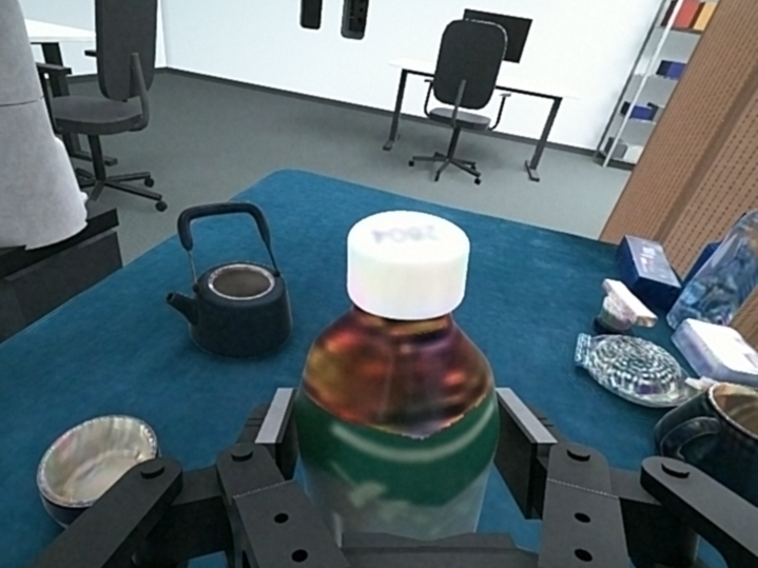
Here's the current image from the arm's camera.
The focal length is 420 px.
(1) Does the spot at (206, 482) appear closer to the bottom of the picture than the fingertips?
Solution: yes
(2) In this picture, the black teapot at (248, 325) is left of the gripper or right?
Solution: left
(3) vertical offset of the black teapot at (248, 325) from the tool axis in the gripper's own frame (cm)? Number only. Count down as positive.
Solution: 2.7
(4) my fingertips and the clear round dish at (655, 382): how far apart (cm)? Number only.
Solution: 37.5
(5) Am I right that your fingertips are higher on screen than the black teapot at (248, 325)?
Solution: no
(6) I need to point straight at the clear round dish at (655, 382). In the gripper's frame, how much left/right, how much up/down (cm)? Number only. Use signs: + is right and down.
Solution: 27.2, 8.9
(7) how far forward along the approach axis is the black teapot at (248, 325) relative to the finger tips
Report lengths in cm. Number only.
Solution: 22.0
